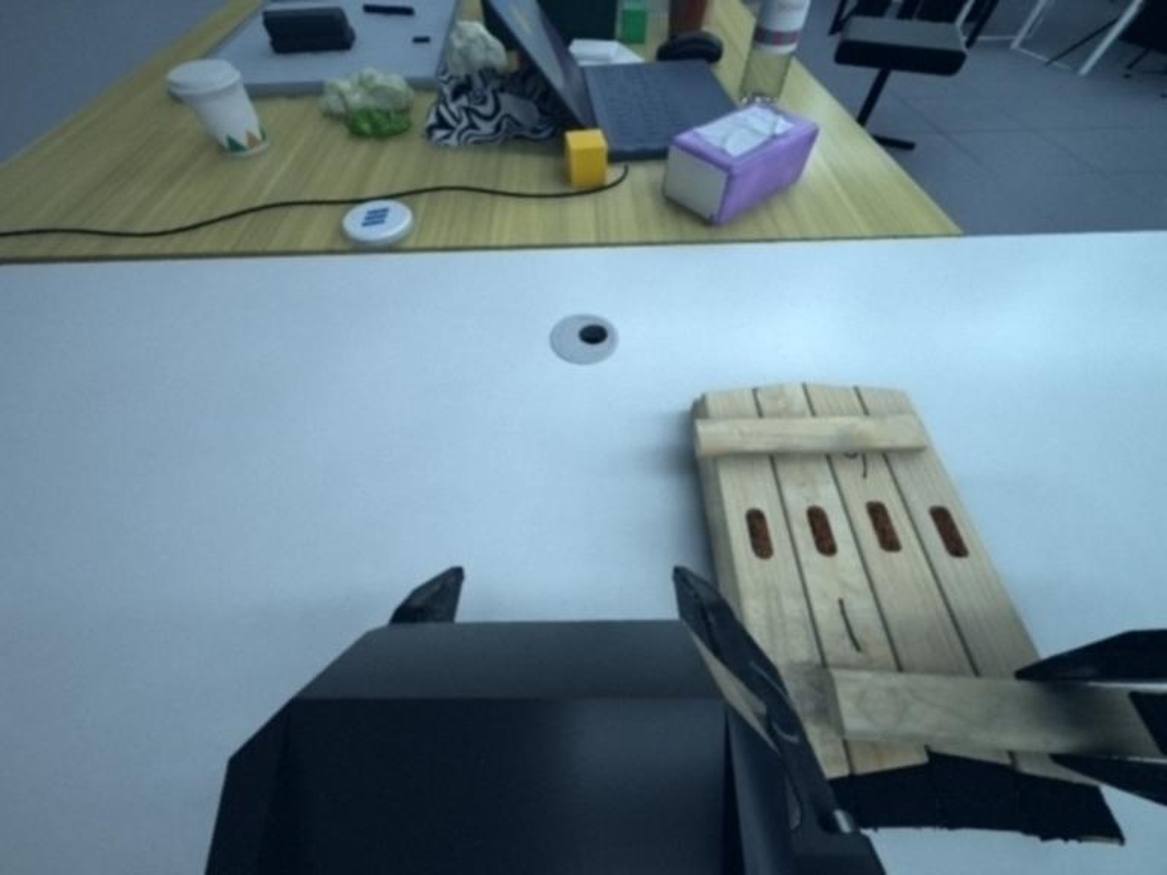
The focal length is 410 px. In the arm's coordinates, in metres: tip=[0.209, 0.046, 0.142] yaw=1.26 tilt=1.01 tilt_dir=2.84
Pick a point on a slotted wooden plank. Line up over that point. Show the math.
Slotted wooden plank: pixel (865, 486)
Going straight down, the gripper lands at: (576, 623)
Error right in the image: about 0.172 m
Error up in the image: about 0.069 m
Image right, in the arm's axes = (cos(yaw), sin(yaw)) = (cos(1.26), sin(1.26)) = (0.306, 0.952)
Image up, in the arm's axes = (-sin(yaw), cos(yaw)) = (-0.952, 0.306)
Move = error right * image right + error up * image up = 0.172 * (0.306, 0.952) + 0.069 * (-0.952, 0.306) = (-0.013, 0.185) m
New position = tip + move = (0.209, 0.046) + (-0.013, 0.185) = (0.196, 0.231) m
Length of the move = sqrt((-0.013)^2 + 0.185^2) = 0.185 m
Lined up before the move (within 0.02 m)? 0.185 >= 0.02, so no
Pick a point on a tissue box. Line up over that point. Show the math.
Tissue box: pixel (711, 183)
Going straight down, the gripper lands at: (576, 623)
Error right in the image: about 0.136 m
Error up in the image: about 0.410 m
Image right, in the arm's axes = (cos(yaw), sin(yaw)) = (cos(1.26), sin(1.26)) = (0.306, 0.952)
Image up, in the arm's axes = (-sin(yaw), cos(yaw)) = (-0.952, 0.306)
Move = error right * image right + error up * image up = 0.136 * (0.306, 0.952) + 0.410 * (-0.952, 0.306) = (-0.349, 0.255) m
New position = tip + move = (0.209, 0.046) + (-0.349, 0.255) = (-0.140, 0.301) m
Length of the move = sqrt((-0.349)^2 + 0.255^2) = 0.432 m
Lined up before the move (within 0.02 m)? 0.432 >= 0.02, so no
